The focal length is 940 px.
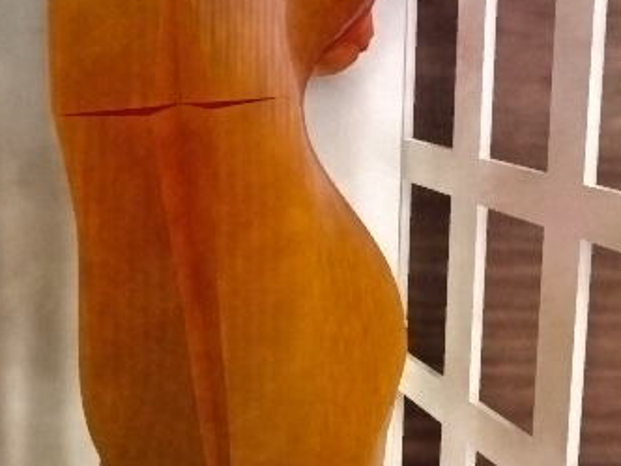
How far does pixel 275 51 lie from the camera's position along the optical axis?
68 mm

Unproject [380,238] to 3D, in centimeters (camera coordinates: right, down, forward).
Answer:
(1.0, 0.1, 13.6)

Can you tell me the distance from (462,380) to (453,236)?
0.019 metres

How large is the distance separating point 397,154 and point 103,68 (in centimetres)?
7.3

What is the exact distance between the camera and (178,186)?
0.217 ft

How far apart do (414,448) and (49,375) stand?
5.6cm

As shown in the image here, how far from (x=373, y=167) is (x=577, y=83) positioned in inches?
1.59

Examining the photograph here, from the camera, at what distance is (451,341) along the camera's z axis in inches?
4.95

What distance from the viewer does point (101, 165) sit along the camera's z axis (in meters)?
0.067

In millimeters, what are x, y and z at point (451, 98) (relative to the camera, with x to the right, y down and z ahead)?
(20, -19, 135)

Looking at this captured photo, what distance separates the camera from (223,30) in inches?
2.56

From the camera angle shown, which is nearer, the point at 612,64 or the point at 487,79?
the point at 487,79

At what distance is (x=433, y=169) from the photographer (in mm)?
126

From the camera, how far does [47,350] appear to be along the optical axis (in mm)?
131

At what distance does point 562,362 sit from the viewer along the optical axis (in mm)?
105

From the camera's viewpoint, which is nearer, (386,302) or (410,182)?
(386,302)

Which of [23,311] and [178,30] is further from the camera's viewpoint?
[23,311]

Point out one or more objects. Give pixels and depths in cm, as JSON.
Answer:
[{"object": "orange cloth", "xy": [242, 453], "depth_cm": 7.1}]
